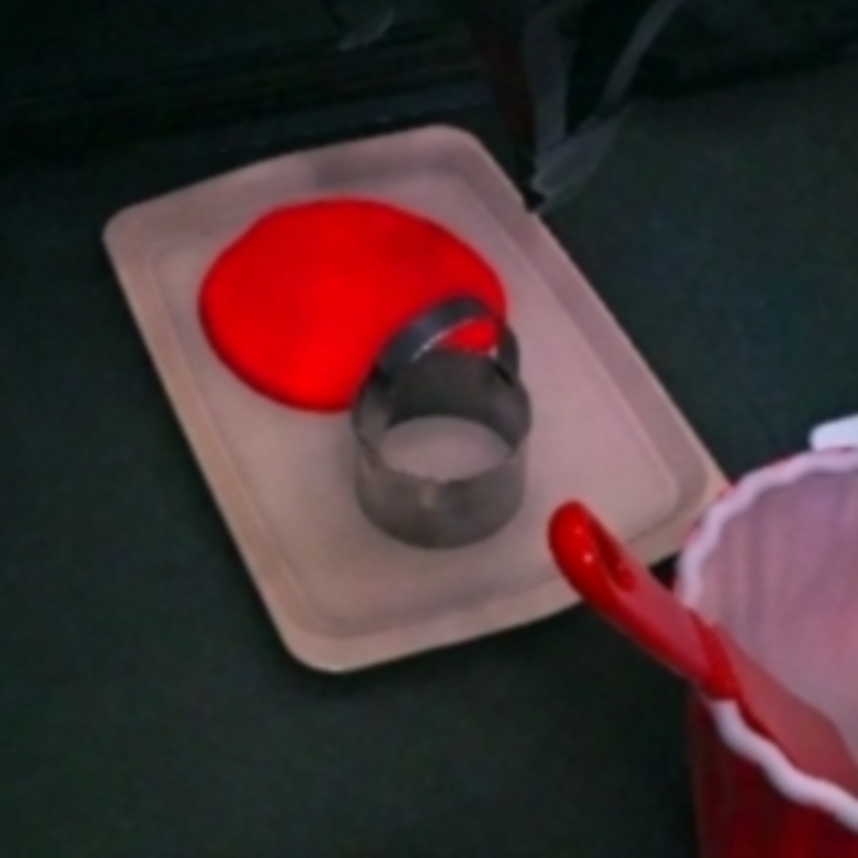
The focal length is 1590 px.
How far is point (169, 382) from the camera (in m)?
0.520
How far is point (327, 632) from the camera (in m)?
0.462
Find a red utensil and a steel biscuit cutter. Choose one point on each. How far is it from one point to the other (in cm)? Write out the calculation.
Red utensil: at (672, 645), depth ≈ 30.6 cm
Steel biscuit cutter: at (471, 376), depth ≈ 50.8 cm
Offset in the image plane ≈ 6.2 cm
Depth offset = 50.8 - 30.6 = 20.2 cm
Straight-line distance = sqrt(offset in the image plane^2 + depth offset^2) = sqrt(6.2^2 + 20.2^2) = 21.1 cm
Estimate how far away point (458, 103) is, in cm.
64.8
